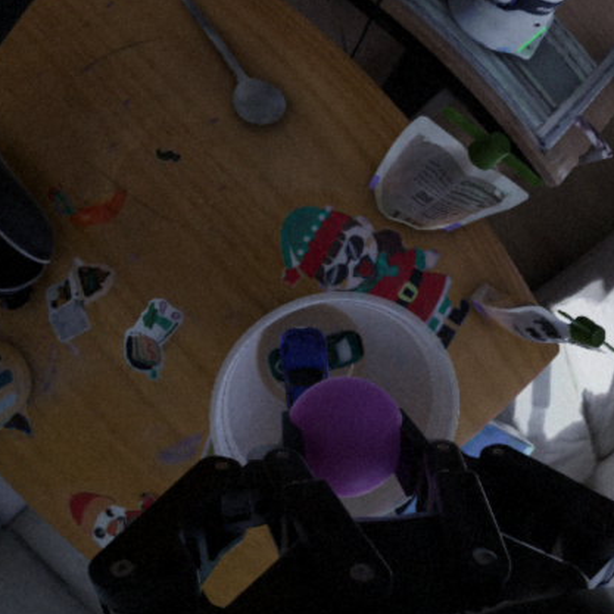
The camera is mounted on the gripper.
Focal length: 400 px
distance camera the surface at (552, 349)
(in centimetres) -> Roughly 33.1 cm
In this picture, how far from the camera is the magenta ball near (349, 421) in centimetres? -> Roughly 13.4 cm
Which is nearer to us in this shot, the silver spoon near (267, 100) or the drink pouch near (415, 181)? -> The drink pouch
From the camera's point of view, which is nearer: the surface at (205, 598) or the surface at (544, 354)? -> The surface at (205, 598)
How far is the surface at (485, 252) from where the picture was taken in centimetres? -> Roughly 31.4 cm
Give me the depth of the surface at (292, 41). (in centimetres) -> Roughly 28.2 cm
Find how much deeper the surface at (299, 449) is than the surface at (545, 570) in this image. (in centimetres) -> Roughly 6.2 cm
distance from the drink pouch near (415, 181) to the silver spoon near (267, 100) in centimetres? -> Roughly 13.3 cm
